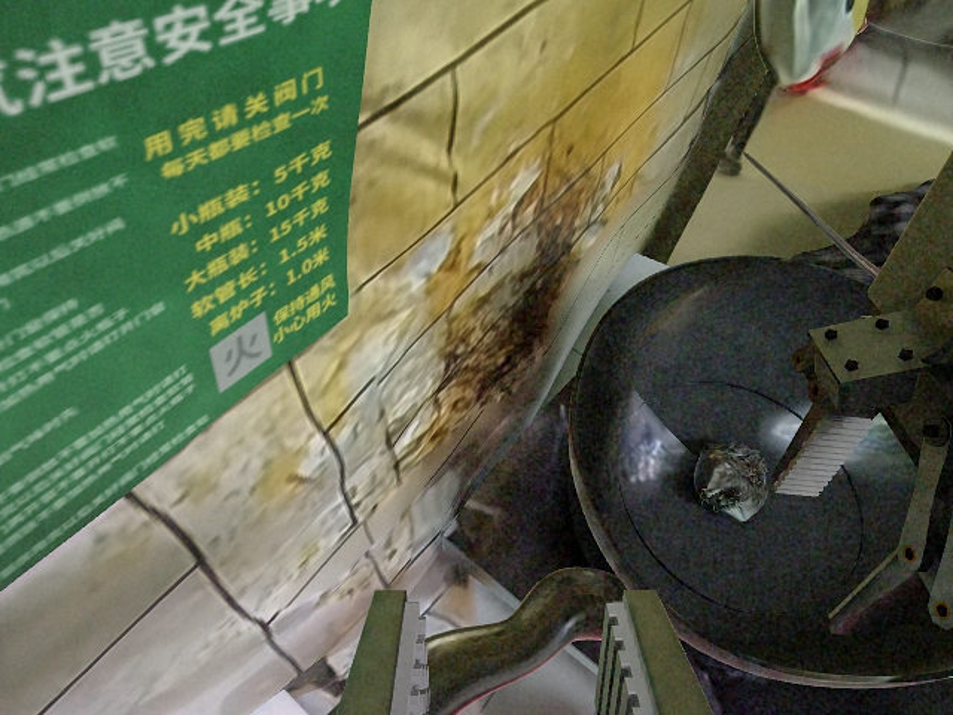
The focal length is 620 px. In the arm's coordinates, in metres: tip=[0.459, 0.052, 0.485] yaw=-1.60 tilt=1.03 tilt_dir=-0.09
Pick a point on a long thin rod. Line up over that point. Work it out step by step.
Long thin rod: pixel (819, 224)
Going straight down, the gripper lands: below the image
Error right in the image ~ 0.243 m
Error up in the image ~ 0.294 m
Image right, in the arm's axes = (cos(yaw), sin(yaw)) = (cos(-1.60), sin(-1.60)) = (-0.029, -1.000)
Image up, in the arm's axes = (-sin(yaw), cos(yaw)) = (1.000, -0.029)
Move = error right * image right + error up * image up = 0.243 * (-0.029, -1.000) + 0.294 * (1.000, -0.029) = (0.287, -0.252) m
New position = tip + move = (0.459, 0.052) + (0.287, -0.252) = (0.746, -0.200) m
Length of the move = sqrt(0.287**2 + (-0.252)**2) = 0.382 m
Already lined up (within 0.02 m)? 0.382 >= 0.02, so no
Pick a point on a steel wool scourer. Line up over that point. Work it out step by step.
Steel wool scourer: pixel (724, 472)
Going straight down, the gripper lands: below the image
Error right in the image ~ 0.187 m
Error up in the image ~ 0.156 m
Image right, in the arm's axes = (cos(yaw), sin(yaw)) = (cos(-1.60), sin(-1.60)) = (-0.029, -1.000)
Image up, in the arm's axes = (-sin(yaw), cos(yaw)) = (1.000, -0.029)
Move = error right * image right + error up * image up = 0.187 * (-0.029, -1.000) + 0.156 * (1.000, -0.029) = (0.151, -0.192) m
New position = tip + move = (0.459, 0.052) + (0.151, -0.192) = (0.610, -0.140) m
Length of the move = sqrt(0.151**2 + (-0.192)**2) = 0.244 m
Already lined up (within 0.02 m)? 0.244 >= 0.02, so no
